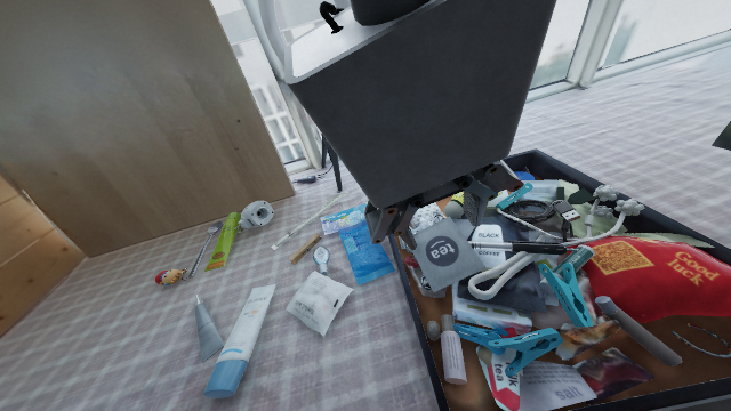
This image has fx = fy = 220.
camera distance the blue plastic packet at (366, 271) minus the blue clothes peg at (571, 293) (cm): 15
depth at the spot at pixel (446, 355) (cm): 22
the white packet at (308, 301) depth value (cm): 30
